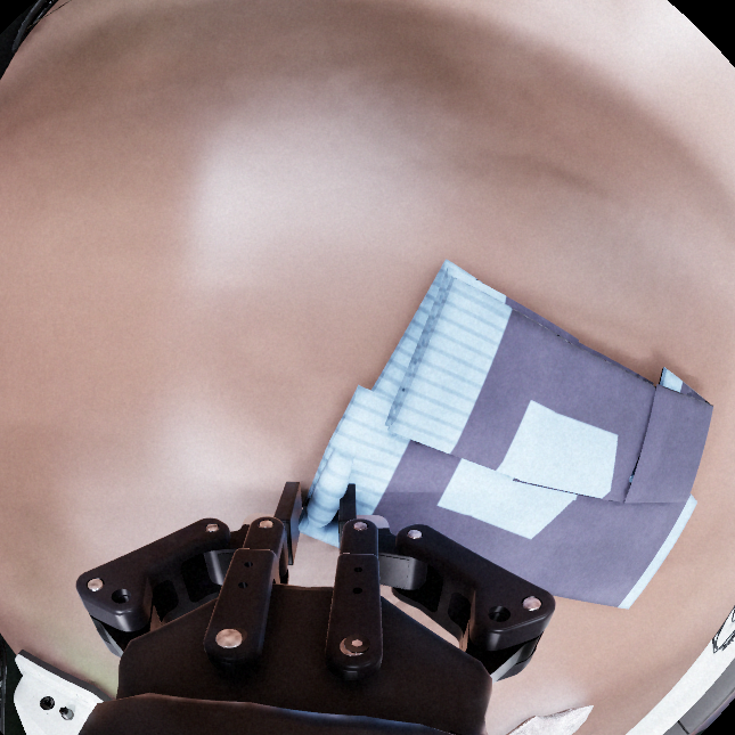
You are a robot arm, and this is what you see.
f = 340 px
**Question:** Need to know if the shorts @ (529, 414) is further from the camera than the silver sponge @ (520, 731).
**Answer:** No.

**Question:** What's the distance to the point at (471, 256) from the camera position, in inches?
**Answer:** Maybe 6.2 inches.

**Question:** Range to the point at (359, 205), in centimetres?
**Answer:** Around 15.2 centimetres.

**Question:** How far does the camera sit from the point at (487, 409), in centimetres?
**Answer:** Close to 15.1 centimetres.

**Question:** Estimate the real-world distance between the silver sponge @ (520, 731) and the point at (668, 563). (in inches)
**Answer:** ~9.7 inches

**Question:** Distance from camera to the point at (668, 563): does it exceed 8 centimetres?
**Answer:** Yes.

